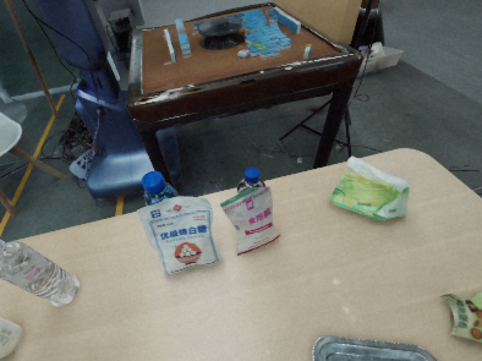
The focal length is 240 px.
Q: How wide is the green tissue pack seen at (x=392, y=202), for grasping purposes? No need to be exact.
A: 3 inches
